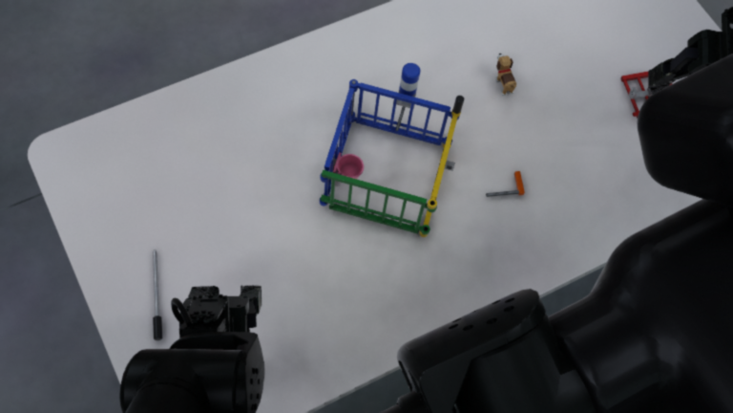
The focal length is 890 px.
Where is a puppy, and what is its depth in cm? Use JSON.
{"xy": [506, 71], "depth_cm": 151.9}
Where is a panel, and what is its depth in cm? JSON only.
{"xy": [324, 197], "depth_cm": 139.4}
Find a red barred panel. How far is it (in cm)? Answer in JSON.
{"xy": [647, 94], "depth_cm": 154.5}
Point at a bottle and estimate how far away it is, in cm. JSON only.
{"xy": [412, 76], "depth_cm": 135.9}
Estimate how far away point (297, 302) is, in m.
1.348
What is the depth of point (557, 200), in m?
1.453
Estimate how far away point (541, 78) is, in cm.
155.7
